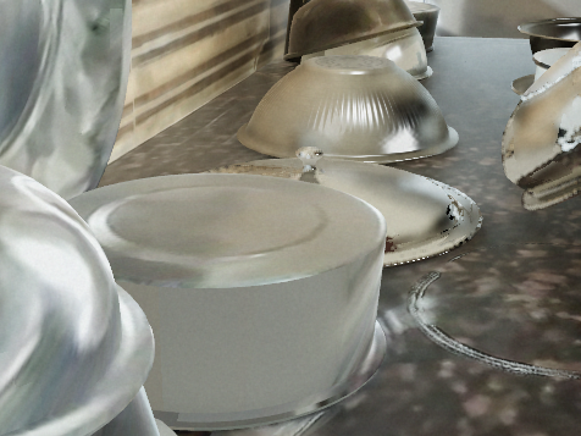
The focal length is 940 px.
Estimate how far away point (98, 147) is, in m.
0.62
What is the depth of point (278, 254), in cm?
37.8
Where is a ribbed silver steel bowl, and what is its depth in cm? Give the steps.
Pixel: (330, 103)
Edge pixels: (258, 102), (441, 114)
Size in the image = sqrt((441 - 258)**2 + (114 - 102)**2) = 183 px
Actual size ~ 14.9 cm
Distance = focal length * actual size / size in the image = 940 * 14.9 / 183 = 76.5 cm
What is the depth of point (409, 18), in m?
1.02
